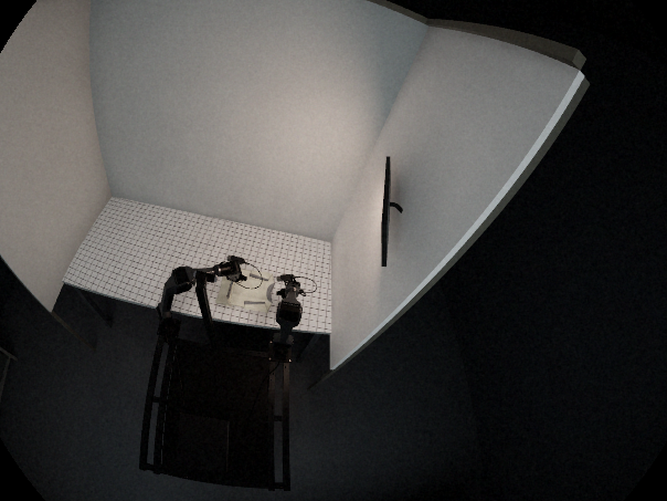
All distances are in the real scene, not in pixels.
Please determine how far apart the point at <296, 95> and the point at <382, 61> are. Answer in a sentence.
The distance of the point at <296, 95> from the point at <382, 61> is about 450 mm.
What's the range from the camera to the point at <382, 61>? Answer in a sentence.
From where the picture was taken, the point at <382, 61> is about 1003 mm away.
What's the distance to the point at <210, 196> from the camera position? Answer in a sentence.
From the lens, the point at <210, 196> is about 1606 mm away.
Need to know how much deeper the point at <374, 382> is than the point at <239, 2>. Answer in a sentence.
In this image, the point at <374, 382> is behind the point at <239, 2> by roughly 1335 mm.
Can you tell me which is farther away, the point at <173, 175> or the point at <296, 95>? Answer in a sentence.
Comparing the point at <296, 95> and the point at <173, 175>, the more distant object is the point at <173, 175>.
